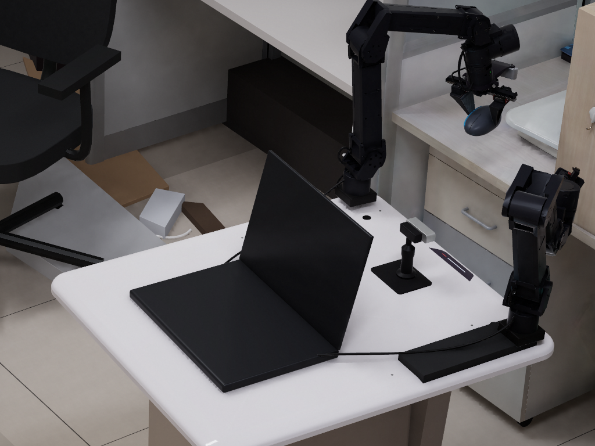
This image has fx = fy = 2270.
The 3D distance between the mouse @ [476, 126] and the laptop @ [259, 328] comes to 0.78 m.
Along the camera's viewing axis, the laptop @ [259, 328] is 4.45 m out.
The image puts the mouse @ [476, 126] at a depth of 4.93 m.
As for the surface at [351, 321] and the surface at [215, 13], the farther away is the surface at [215, 13].
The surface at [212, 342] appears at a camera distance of 4.40 m.
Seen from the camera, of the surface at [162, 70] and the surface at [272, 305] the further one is the surface at [162, 70].
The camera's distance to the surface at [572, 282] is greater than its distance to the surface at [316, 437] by 0.82 m.
